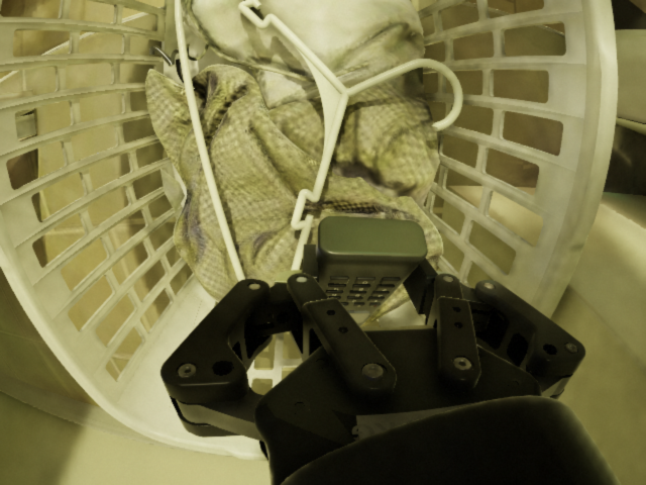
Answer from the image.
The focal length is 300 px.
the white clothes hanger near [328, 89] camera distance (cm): 23
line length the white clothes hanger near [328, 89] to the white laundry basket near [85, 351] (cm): 31
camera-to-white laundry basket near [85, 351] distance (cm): 20
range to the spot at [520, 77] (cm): 32
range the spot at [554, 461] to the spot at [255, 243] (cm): 30
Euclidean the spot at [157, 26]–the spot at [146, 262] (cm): 28
